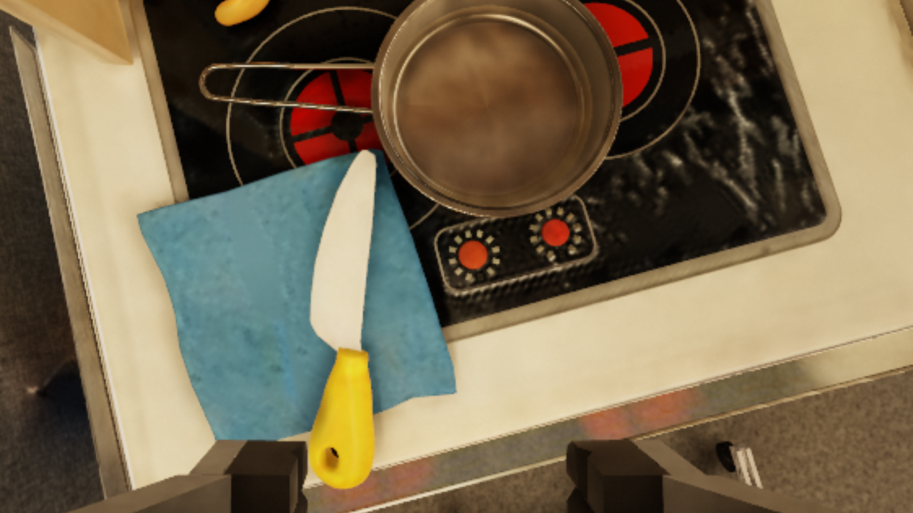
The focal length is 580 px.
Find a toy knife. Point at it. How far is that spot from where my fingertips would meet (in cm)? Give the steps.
Where the fingertips would meet: at (436, 482), depth ≈ 9.9 cm
Toy knife: at (357, 447), depth ≈ 23.1 cm
Forward = object depth - fingertip depth = 23.1 - 9.9 = 13.2 cm
Right of the fingertips ≈ -2.2 cm
Down from the fingertips ≈ 5.1 cm
Straight-line distance = √(forward² + right² + down²) = √(13.2² + (-2.2)² + 5.1²) = 14.3 cm
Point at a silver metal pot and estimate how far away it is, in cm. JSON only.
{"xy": [500, 126], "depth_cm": 25.4}
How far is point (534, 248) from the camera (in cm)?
25.0
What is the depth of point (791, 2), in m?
0.258
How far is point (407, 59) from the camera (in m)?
0.257
